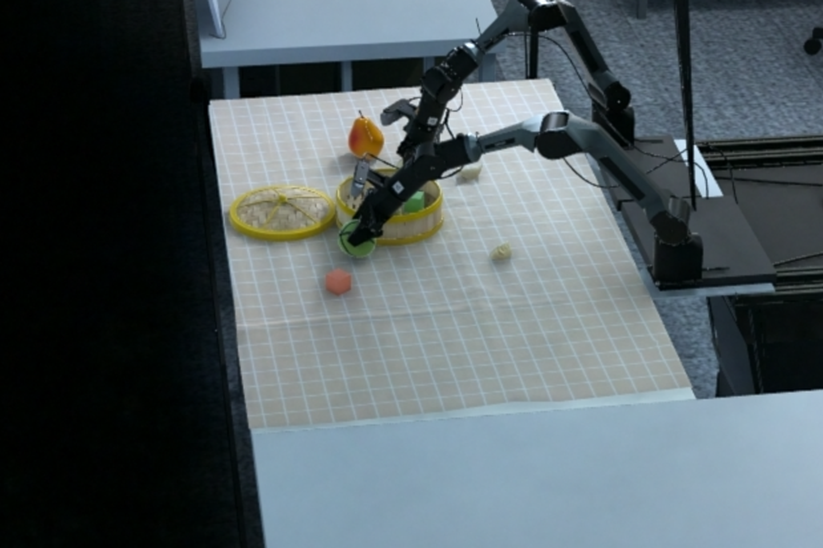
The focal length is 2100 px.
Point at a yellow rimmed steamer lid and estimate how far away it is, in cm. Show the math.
Position in the image: (287, 222)
Edges: (228, 213), (336, 213)
Size in pixels = 336 − 228 = 108 px
Actual size ≈ 22.0 cm
Depth = focal length × actual size / size in pixels = 2100 × 22.0 / 108 = 427.8 cm
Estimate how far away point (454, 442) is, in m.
3.63
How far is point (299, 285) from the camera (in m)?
4.08
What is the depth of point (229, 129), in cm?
465.9
